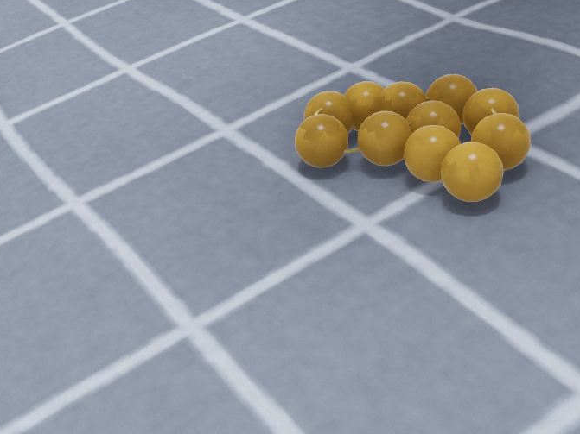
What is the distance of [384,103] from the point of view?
0.167m

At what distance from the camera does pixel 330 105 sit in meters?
0.167

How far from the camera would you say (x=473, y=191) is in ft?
0.473

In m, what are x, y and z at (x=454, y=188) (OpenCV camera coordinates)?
(0.030, -0.005, 0.146)

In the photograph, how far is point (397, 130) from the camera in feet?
0.513

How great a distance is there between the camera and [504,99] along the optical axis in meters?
0.158

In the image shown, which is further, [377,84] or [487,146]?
[377,84]

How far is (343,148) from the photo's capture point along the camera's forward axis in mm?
162

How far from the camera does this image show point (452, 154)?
146 millimetres

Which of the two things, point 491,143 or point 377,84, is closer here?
point 491,143

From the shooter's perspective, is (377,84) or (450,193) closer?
(450,193)

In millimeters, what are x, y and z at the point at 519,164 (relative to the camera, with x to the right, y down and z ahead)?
(44, -10, 154)

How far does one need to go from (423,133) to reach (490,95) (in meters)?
0.018

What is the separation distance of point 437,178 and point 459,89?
0.024 meters

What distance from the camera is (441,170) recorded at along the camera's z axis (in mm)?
149
